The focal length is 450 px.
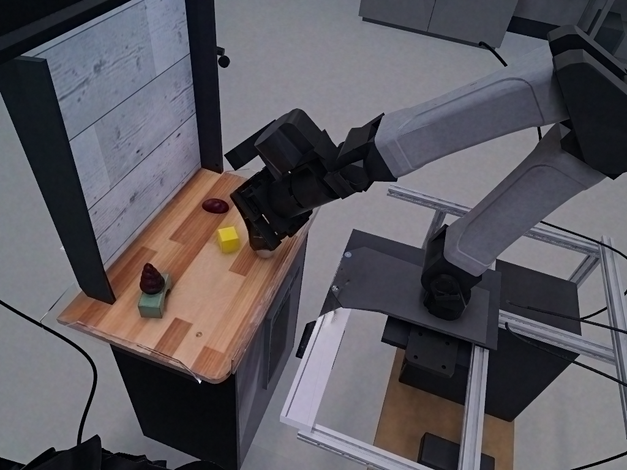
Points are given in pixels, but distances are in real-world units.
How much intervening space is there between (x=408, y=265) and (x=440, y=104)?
31.9 cm

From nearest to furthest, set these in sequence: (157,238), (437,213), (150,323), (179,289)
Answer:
(150,323), (179,289), (157,238), (437,213)

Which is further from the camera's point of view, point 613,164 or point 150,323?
point 150,323

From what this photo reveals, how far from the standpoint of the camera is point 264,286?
700 millimetres

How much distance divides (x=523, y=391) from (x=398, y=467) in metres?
0.456

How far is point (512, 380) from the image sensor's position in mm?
868

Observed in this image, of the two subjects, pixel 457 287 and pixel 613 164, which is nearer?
pixel 613 164

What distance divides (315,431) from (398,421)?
443mm

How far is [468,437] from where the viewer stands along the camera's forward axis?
55.5cm

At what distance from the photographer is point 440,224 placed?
0.931m

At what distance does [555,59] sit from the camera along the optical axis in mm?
391

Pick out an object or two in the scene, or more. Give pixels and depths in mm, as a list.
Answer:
- dark red egg [214,202]: 799 mm
- yellow block [230,239]: 723 mm
- green arch block [149,308]: 623 mm
- dark red ridged cone [154,278]: 622 mm

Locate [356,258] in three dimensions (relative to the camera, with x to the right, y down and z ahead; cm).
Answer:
(6.8, 3.8, 72.3)

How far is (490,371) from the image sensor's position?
2.860 feet

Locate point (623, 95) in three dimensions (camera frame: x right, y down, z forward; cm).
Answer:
(25.7, -11.6, 37.6)

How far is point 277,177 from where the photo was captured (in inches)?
24.09

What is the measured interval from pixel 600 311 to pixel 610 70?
21.77 inches

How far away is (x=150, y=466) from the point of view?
0.536m
